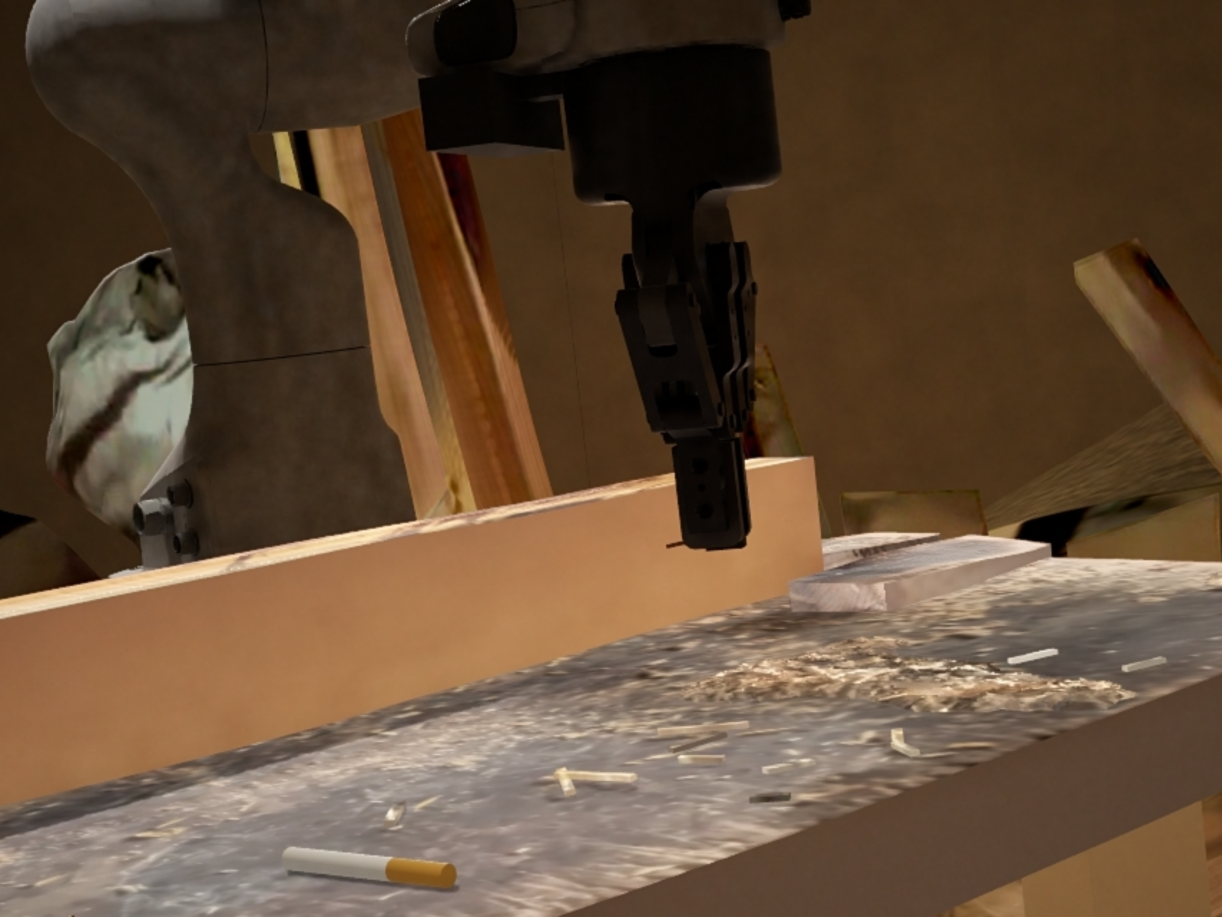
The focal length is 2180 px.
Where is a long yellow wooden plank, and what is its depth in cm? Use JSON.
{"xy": [334, 644], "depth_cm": 95.9}
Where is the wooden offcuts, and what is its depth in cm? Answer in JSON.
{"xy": [1141, 314], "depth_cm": 218.0}
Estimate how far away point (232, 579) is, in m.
0.926
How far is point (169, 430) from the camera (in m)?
2.146
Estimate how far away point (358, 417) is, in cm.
133.5
